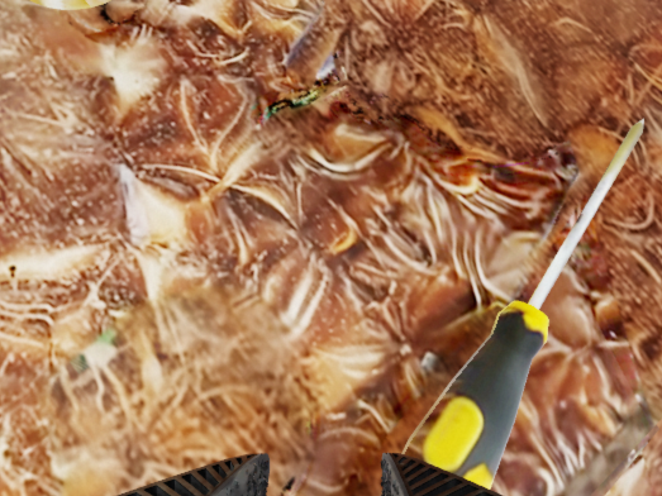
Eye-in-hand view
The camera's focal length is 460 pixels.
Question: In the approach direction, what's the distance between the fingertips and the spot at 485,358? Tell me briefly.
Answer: I'd say 46 millimeters.

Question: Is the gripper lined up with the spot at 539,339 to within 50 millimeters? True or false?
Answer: False

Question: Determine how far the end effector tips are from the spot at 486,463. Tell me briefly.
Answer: It measures 57 millimeters.

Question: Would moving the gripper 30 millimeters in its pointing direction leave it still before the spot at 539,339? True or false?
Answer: True

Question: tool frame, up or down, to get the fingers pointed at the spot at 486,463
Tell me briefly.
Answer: Shift down.

